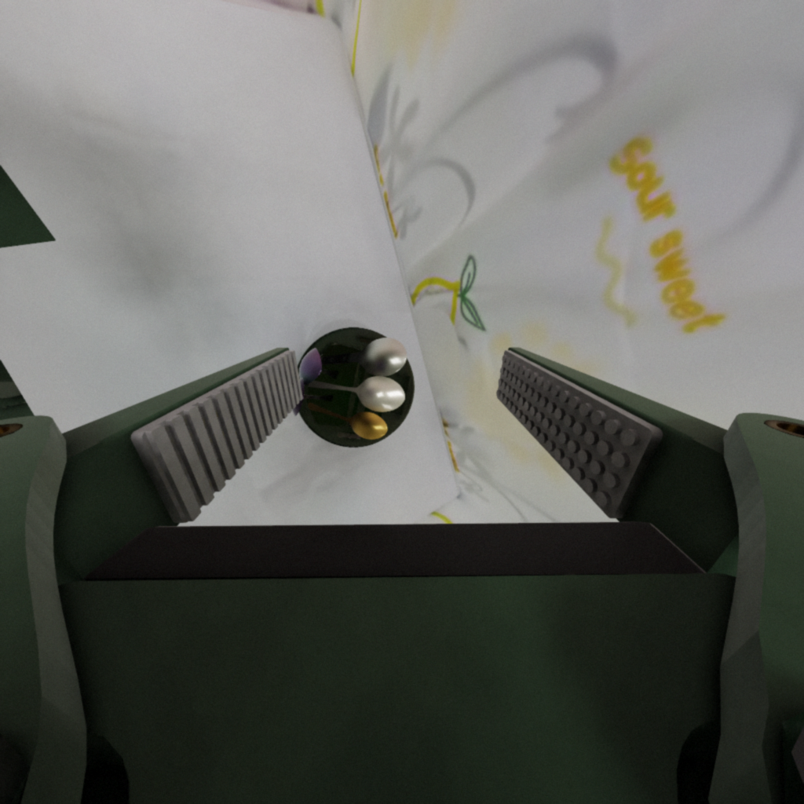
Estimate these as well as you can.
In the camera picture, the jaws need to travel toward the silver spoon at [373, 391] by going down.
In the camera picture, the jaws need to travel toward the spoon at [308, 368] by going down.
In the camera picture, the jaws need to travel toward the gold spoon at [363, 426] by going down.
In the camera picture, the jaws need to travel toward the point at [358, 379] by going down.
